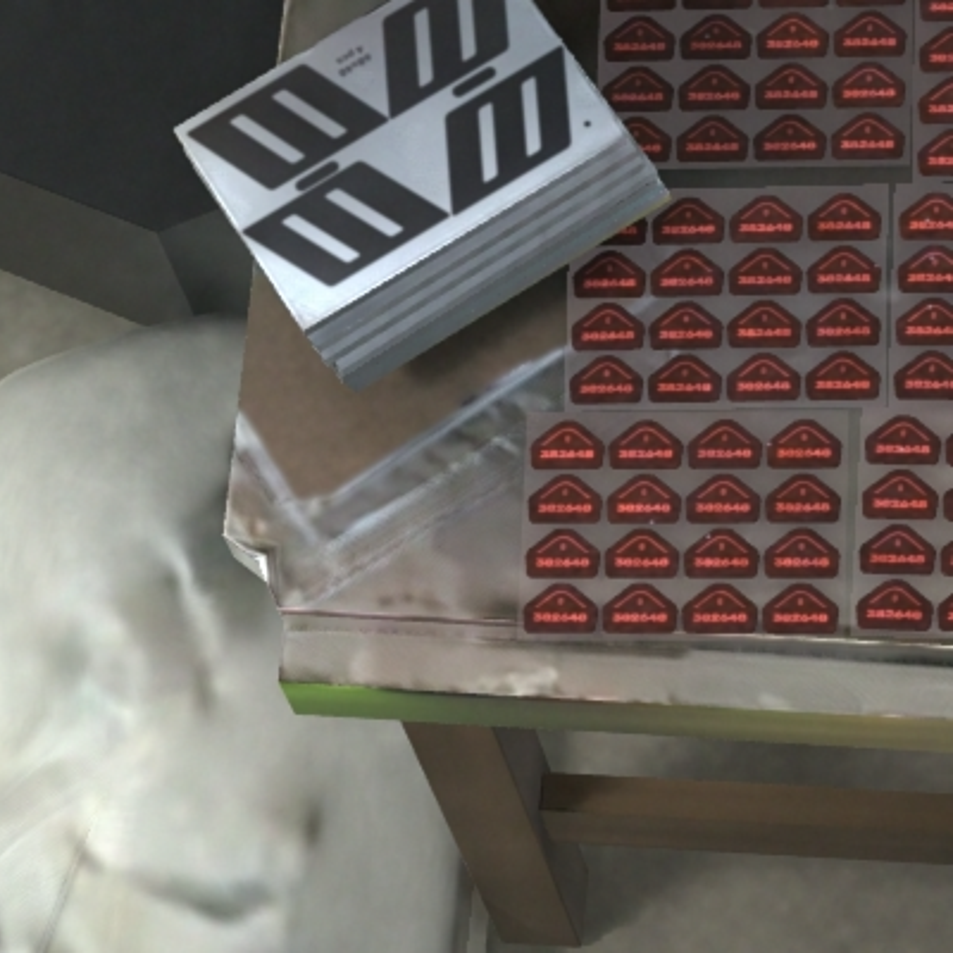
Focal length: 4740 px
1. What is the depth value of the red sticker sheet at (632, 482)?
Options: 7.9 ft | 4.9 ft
7.9 ft
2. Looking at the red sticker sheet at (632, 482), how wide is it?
0.5 ft
